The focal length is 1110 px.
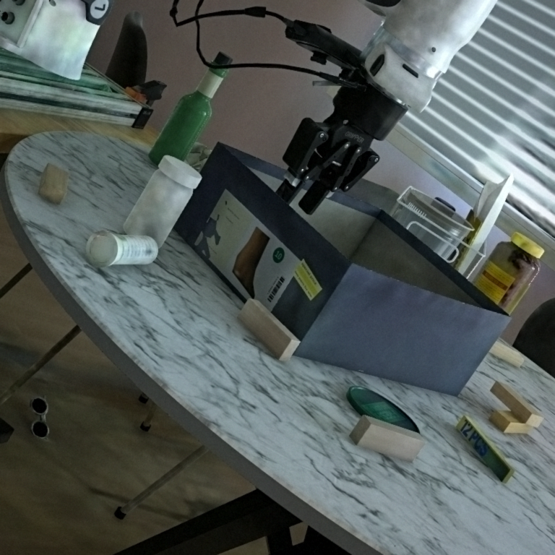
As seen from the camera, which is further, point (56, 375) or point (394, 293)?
point (56, 375)

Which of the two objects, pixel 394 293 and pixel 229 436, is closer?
pixel 229 436

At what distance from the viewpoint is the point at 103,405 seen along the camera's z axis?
2584 mm

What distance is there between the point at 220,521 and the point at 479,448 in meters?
0.368

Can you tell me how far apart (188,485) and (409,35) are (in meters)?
1.504

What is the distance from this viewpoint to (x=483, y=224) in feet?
5.512

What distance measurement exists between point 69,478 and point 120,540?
0.183 meters

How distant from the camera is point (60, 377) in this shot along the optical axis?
2.584m

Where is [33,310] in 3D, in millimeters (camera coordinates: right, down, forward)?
(-622, 84, 2837)

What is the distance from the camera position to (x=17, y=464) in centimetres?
215.1

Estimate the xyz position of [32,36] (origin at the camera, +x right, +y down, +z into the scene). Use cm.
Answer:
(-33.9, -33.3, 153.5)

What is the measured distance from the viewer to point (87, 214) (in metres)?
1.167

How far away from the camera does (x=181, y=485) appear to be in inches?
96.38

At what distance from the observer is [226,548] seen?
56.86 inches

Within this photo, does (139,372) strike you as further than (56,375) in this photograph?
No

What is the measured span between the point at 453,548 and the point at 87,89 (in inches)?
39.66

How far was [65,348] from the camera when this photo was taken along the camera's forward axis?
2740mm

